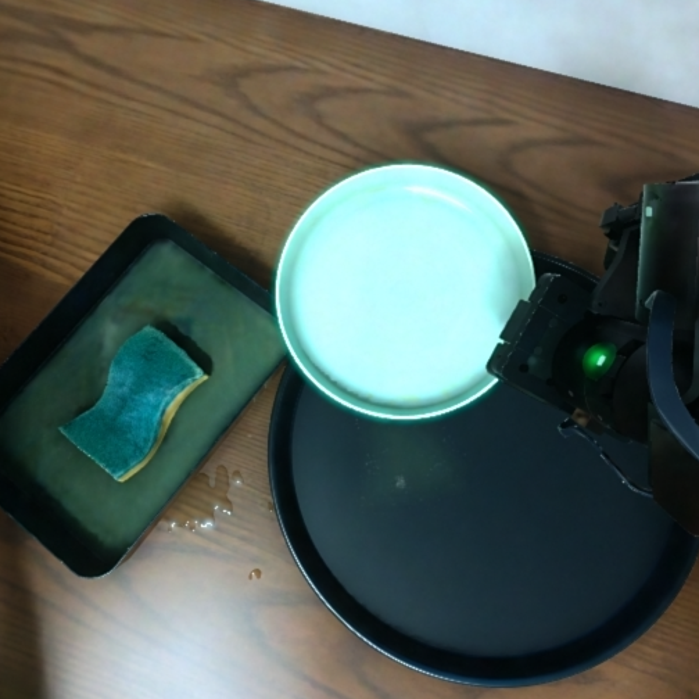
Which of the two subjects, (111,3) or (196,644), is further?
(111,3)

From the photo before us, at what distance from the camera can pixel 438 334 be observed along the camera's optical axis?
1.507 feet

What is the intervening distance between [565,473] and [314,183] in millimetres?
351

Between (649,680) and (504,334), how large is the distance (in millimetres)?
336

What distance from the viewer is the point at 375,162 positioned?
0.608 metres

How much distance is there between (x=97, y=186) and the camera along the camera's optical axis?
0.608m

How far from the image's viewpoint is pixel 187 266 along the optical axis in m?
0.576

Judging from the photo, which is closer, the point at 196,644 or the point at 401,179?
the point at 401,179

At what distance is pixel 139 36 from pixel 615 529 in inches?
25.92

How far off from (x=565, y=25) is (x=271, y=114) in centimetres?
28.6

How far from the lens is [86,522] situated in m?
0.522

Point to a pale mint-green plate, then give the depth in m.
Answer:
(455, 264), 0.464 m

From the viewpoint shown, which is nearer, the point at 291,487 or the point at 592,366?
the point at 592,366

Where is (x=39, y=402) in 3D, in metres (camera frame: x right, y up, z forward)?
(-0.272, -0.047, 0.548)

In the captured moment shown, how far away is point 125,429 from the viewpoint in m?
0.518

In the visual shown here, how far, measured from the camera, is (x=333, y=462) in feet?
1.759

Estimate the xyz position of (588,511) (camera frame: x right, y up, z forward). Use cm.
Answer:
(20.0, -13.5, 52.2)

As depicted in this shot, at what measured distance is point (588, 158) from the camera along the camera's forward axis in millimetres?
605
